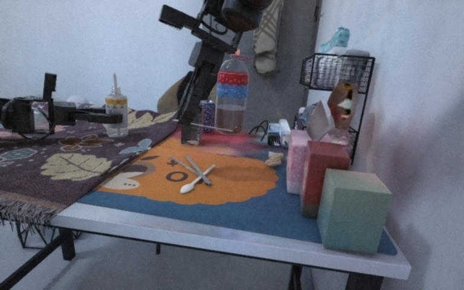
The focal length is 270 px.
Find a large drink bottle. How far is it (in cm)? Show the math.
Position in the image: (226, 88)
Opposite edges: (228, 134), (236, 54)
Size in pixels = √((236 - 228)² + (134 - 54)²) = 80 px
Actual size ≈ 27.4 cm
Depth = focal length · actual size / size in pixels = 270 · 27.4 / 80 = 92.5 cm
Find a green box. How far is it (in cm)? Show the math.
Position in the image: (340, 207)
Opposite edges: (347, 250), (360, 172)
Size in pixels = √((360 - 347)² + (250 - 172)²) = 79 px
Actual size ≈ 12.4 cm
Depth = focal length · actual size / size in pixels = 270 · 12.4 / 79 = 42.4 cm
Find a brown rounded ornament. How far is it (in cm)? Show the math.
Position in the image: (338, 109)
Opposite edges: (336, 127), (347, 83)
Size in pixels = √((347 - 336)² + (127 - 83)²) = 45 px
Actual size ≈ 11.2 cm
Depth = focal length · actual size / size in pixels = 270 · 11.2 / 45 = 67.2 cm
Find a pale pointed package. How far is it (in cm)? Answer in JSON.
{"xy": [323, 117], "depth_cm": 57.3}
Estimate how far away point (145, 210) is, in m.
0.488
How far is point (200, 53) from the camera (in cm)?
56.2
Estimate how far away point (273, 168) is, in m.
0.714
